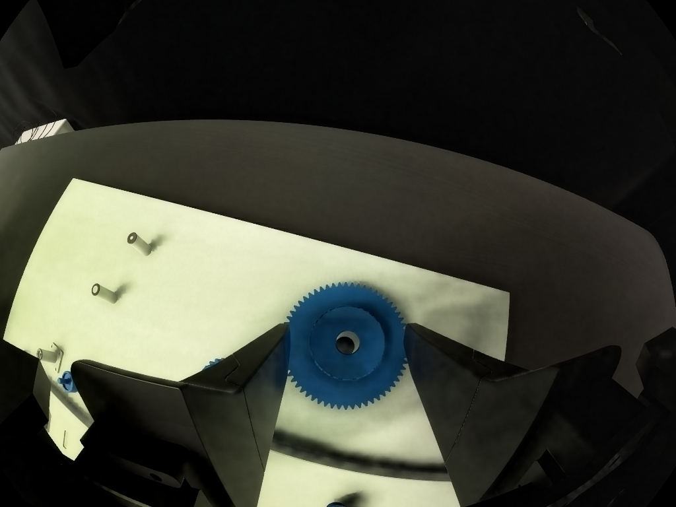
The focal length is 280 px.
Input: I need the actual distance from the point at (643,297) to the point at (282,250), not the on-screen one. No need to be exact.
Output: 36 cm
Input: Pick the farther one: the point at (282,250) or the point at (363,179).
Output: the point at (363,179)
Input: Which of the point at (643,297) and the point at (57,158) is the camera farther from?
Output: the point at (57,158)
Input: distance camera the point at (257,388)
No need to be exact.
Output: 6 cm
